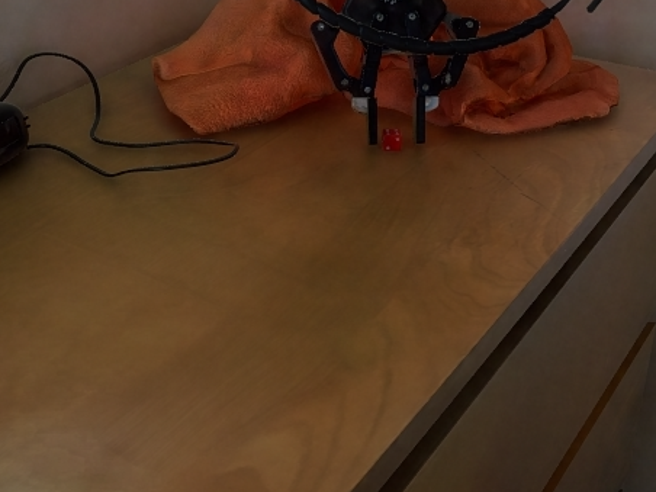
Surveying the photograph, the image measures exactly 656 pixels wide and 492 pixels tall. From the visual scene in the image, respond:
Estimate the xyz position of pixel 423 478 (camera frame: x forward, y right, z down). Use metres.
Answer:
(0.675, 0.054, 0.133)

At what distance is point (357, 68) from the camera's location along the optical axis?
3.468ft

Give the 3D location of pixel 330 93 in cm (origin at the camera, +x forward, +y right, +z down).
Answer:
(101.6, 0.2, -13.2)

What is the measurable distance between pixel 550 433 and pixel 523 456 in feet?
0.23

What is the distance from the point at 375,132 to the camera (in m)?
0.94

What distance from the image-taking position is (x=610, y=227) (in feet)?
3.09

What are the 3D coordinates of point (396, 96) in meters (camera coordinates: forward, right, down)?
(1.001, 0.059, -0.128)

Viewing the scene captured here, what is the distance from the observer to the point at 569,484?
3.477ft

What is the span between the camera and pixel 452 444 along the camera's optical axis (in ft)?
2.33

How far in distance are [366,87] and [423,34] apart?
0.06 meters

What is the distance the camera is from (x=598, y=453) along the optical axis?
114.8 centimetres

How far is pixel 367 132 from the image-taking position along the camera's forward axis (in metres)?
0.95

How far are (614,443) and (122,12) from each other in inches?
25.99

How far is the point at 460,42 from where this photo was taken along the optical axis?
2.543ft

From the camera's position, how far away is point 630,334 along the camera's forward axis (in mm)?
1131
